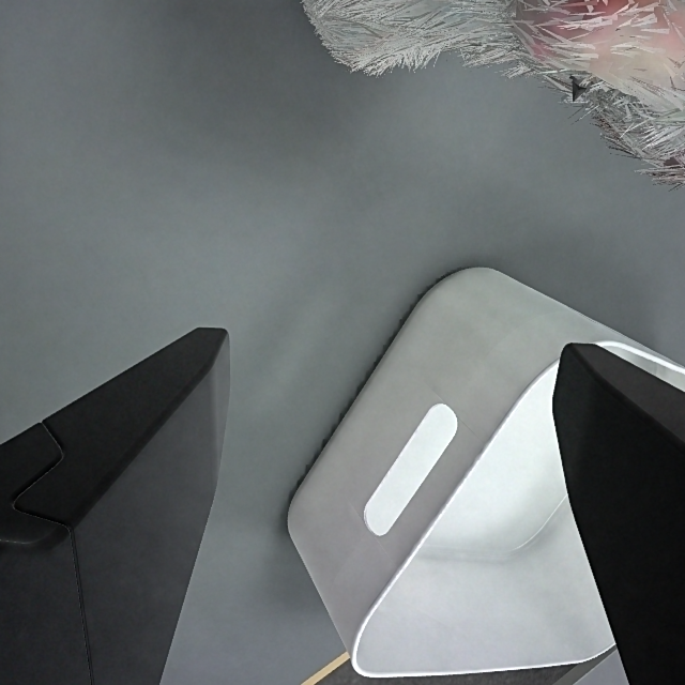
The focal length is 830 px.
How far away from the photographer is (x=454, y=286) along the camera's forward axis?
407 millimetres

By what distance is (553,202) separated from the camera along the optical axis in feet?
1.426

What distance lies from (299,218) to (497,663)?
307 millimetres

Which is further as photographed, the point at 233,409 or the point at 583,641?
the point at 583,641

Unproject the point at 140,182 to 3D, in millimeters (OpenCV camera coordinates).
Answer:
(-75, -59, 306)

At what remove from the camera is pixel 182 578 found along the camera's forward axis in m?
0.090

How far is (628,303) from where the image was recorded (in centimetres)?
52.6

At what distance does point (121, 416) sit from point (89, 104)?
23.2cm

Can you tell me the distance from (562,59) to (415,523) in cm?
27.7

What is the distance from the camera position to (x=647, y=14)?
12.9 cm

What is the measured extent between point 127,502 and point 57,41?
0.236m

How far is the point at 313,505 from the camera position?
0.433 meters

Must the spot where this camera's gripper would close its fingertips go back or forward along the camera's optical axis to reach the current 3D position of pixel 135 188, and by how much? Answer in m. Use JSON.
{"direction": "forward", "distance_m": 0.196}

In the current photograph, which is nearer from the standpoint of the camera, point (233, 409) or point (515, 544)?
point (233, 409)

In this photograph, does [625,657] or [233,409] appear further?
[233,409]

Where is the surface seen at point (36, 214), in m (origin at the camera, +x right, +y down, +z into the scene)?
(-0.108, -0.045, 0.293)

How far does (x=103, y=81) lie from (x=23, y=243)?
0.065 meters

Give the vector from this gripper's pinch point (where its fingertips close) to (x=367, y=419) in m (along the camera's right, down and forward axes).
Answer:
(0.006, 0.035, 0.308)

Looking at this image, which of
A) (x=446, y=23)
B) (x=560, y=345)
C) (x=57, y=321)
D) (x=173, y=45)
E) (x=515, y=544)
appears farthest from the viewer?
(x=515, y=544)

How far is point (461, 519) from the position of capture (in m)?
0.560

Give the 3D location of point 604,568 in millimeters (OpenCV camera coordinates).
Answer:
(30, 26, 93)

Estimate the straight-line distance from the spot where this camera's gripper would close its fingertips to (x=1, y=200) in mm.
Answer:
219

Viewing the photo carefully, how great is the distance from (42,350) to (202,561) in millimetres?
173

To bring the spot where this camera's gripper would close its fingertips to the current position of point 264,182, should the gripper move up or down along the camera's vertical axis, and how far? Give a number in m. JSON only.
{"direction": "up", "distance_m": 0.069}

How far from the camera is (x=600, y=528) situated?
0.307 ft

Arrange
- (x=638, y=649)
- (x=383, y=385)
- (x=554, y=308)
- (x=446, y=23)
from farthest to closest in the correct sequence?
(x=383, y=385) > (x=554, y=308) > (x=446, y=23) > (x=638, y=649)

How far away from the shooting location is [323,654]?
567 mm
